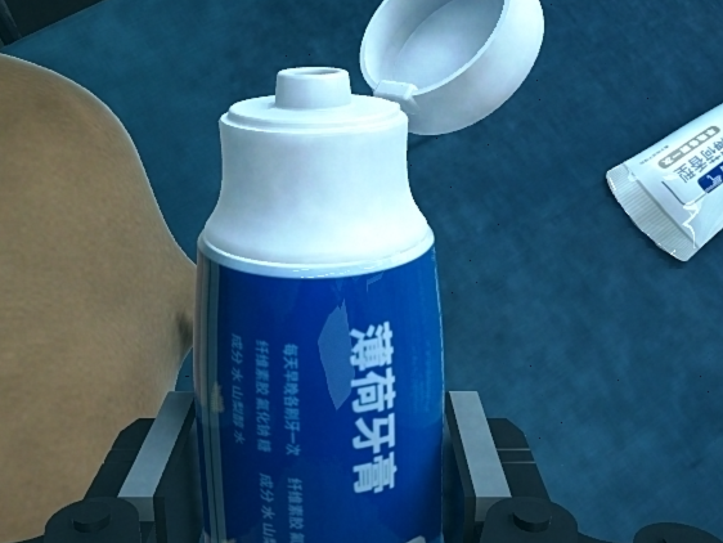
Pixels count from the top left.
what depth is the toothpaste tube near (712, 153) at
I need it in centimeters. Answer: 39.7 cm.
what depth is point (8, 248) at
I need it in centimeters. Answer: 24.9 cm.
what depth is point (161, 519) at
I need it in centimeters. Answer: 12.1 cm.
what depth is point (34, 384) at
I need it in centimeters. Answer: 22.8 cm.
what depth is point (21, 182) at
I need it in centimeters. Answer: 25.5 cm.
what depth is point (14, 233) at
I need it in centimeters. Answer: 25.1 cm.
